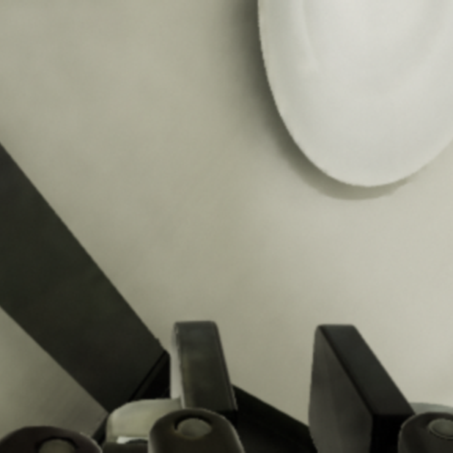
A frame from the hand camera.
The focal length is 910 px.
- L/R of the surface at (386, 312) w.r.t. gripper: right
- the surface at (428, 255) lateral side vs the fingertips: right
